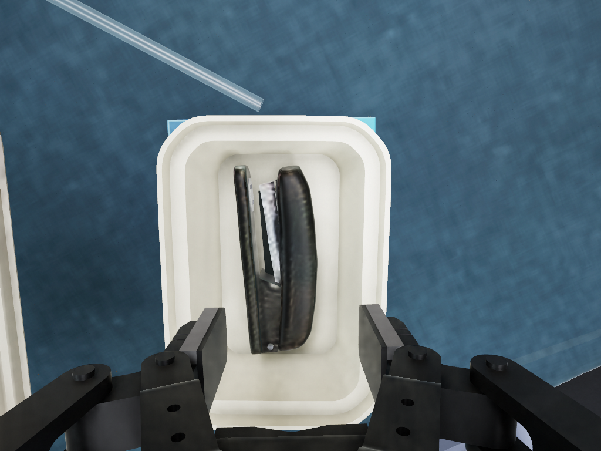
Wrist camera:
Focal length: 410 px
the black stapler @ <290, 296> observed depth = 10.1in.
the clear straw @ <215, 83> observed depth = 11.9in.
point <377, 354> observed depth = 4.8in.
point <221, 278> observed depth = 11.2in.
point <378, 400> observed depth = 3.2in.
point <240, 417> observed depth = 9.7in.
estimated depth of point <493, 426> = 3.9in.
